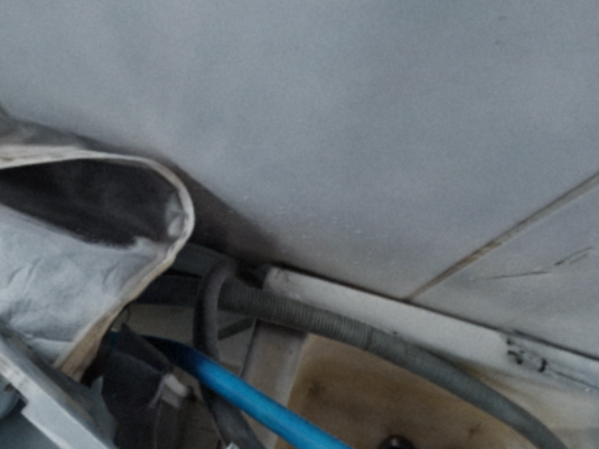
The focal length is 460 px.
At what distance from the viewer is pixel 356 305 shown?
18.33 inches

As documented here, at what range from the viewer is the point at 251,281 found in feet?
1.629

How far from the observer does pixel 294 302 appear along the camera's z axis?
0.422 m

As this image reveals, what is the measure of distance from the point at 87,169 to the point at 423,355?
0.348m

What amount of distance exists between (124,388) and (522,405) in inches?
20.66

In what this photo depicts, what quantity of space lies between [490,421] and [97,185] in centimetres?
63.0

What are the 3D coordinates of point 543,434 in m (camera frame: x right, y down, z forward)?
(0.262, 0.225, 0.522)

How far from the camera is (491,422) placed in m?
0.693

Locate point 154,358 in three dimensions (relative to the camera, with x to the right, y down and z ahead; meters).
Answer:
(-0.080, 0.073, 0.252)

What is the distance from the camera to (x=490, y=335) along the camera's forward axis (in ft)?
1.574

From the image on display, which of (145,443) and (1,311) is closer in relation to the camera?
(1,311)

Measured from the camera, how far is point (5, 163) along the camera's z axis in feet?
0.828

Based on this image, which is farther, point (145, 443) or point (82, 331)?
point (145, 443)

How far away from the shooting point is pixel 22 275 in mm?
220

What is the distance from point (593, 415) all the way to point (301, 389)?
1.175 feet

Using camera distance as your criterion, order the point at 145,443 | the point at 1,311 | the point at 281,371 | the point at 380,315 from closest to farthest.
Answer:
the point at 1,311
the point at 145,443
the point at 281,371
the point at 380,315

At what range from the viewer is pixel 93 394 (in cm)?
25.6

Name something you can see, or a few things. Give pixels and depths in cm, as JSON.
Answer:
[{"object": "long grey rod", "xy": [556, 371], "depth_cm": 46.0}, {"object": "grey ribbed drain hose", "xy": [533, 431], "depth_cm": 51.7}]
